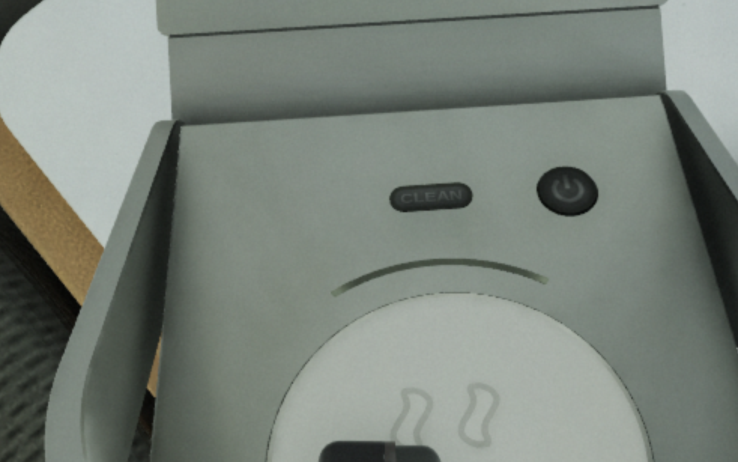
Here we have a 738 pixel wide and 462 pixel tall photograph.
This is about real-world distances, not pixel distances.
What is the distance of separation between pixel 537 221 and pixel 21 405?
45.6cm

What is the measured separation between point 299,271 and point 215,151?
0.111ft

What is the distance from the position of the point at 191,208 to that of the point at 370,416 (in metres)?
0.06

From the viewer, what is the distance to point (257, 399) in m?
0.14

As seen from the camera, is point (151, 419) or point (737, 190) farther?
point (151, 419)

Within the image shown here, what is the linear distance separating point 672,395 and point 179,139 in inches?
4.35

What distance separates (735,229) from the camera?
146 millimetres

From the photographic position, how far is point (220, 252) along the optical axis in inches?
6.31

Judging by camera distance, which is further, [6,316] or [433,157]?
[6,316]

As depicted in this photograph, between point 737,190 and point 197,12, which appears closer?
point 737,190

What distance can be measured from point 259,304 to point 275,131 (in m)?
0.04

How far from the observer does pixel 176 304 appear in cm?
15.5

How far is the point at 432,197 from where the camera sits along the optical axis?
164 millimetres

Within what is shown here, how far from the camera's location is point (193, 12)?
19.0 centimetres

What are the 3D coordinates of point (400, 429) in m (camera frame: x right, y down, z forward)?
(0.005, 0.032, 0.138)

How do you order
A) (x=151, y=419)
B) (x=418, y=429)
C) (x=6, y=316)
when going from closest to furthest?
(x=418, y=429) → (x=6, y=316) → (x=151, y=419)

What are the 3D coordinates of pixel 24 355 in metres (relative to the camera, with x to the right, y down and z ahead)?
(-0.212, 0.077, 0.537)

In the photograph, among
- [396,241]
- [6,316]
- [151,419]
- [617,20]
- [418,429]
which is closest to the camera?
[418,429]

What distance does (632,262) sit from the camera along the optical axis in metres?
0.15

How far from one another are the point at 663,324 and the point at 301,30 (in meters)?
0.10

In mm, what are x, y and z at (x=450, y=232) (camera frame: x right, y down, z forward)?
(15, 0, 160)

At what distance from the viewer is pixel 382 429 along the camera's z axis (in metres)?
0.14

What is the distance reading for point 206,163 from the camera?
0.17 m
